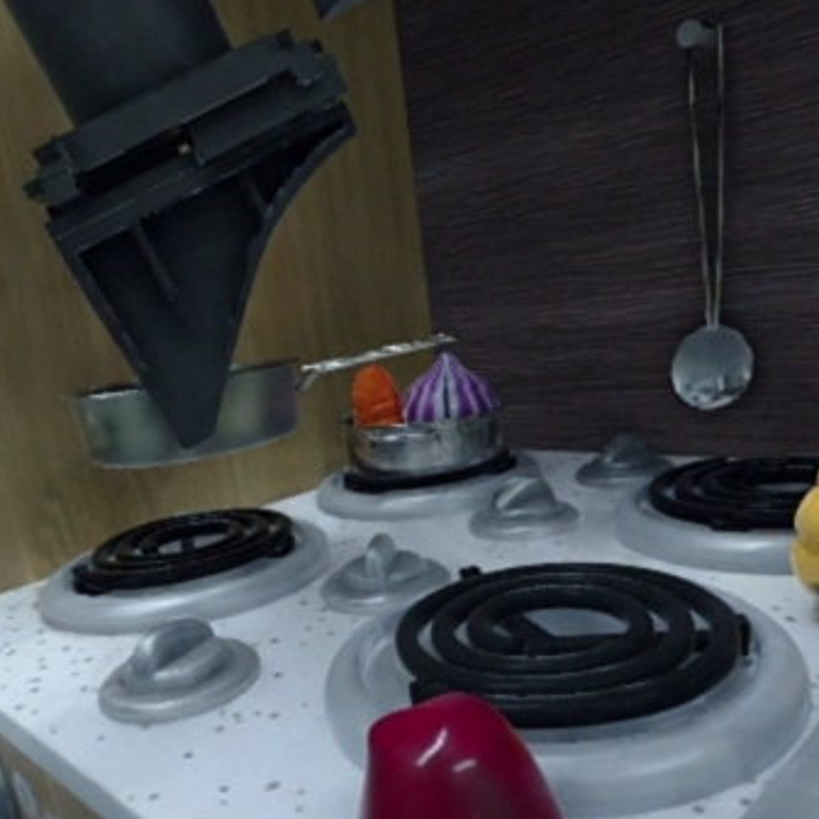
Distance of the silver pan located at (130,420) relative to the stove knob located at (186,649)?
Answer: About 88 millimetres.
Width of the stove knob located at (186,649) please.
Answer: About 23 millimetres.
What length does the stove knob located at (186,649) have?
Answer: About 33 millimetres.
